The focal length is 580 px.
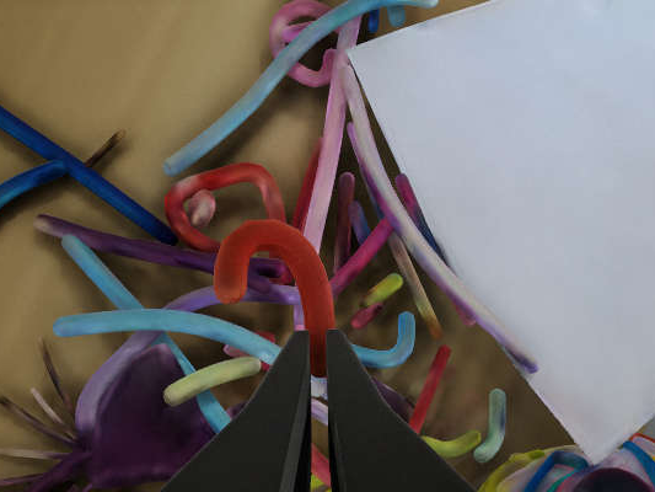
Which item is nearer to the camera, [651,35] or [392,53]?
[392,53]

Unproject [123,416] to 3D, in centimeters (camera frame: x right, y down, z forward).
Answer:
(-7.0, 5.8, 19.7)

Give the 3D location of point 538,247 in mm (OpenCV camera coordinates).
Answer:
(83, 1, 226)

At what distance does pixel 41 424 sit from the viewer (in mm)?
206

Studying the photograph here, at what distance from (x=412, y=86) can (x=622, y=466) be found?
151 mm

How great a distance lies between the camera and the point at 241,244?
0.107 meters

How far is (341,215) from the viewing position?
223mm

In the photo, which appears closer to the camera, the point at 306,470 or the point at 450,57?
the point at 306,470

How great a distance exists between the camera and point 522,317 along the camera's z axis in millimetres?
215

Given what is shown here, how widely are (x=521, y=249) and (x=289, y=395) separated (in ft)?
0.529

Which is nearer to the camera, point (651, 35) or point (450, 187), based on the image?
point (450, 187)

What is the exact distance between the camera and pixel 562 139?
0.751 feet

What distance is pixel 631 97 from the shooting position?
23.9cm

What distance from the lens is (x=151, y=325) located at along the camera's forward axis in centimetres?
18.5

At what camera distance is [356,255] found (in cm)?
21.8

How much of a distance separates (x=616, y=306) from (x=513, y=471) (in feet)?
0.256

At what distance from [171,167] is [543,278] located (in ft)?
0.480

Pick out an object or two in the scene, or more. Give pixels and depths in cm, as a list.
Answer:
- short pale green strip [173, 399]: 18.3 cm
- blue pipe cleaner [5, 122]: 19.3 cm
- red hooked rod [229, 253]: 10.7 cm
